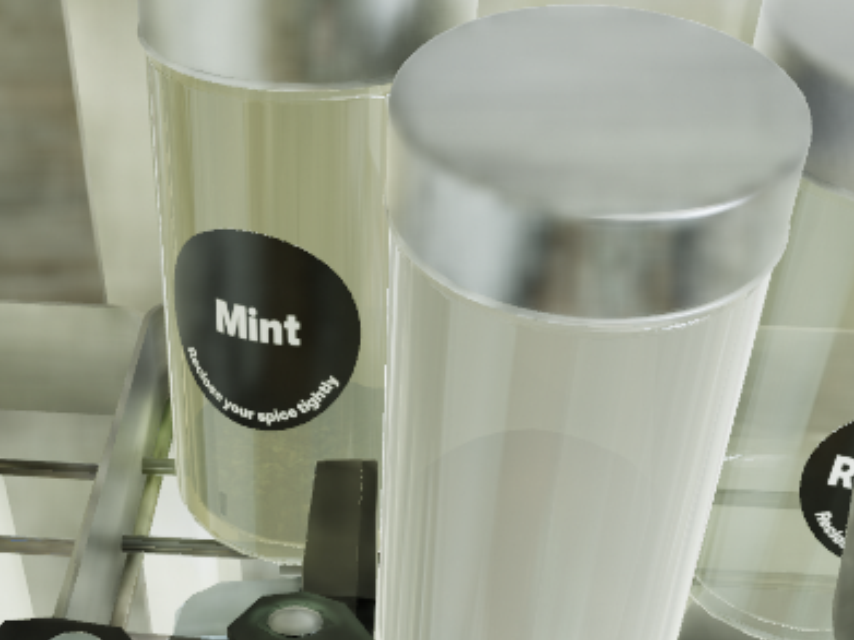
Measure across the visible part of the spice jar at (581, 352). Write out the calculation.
True size ~ 4.0 cm
Edges: (387, 339), (746, 363)
Size in pixels = sqrt((746 - 387)**2 + (363 - 339)**2) = 360 px
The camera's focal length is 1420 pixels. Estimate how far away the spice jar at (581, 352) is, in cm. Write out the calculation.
Distance from the camera = focal length * true size / size in pixels = 1420 * 4.0 / 360 = 15.8 cm
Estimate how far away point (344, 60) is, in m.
0.168
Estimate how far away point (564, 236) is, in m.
0.137
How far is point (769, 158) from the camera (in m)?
0.141
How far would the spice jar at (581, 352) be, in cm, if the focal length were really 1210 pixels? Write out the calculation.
Distance from the camera = focal length * true size / size in pixels = 1210 * 4.0 / 360 = 13.4 cm
